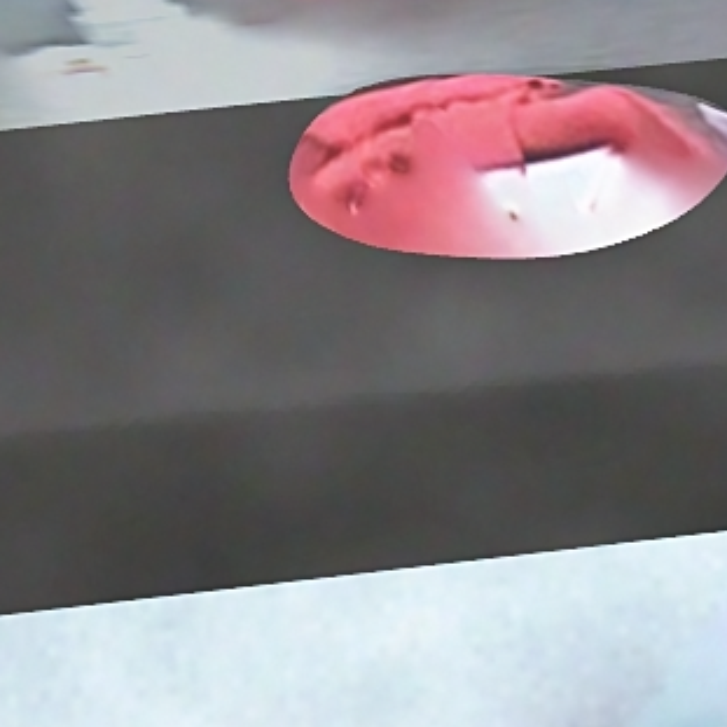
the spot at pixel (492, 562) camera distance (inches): 20.0
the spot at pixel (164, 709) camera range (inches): 20.0
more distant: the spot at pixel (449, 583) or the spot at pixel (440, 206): spot at pixel (440, 206)
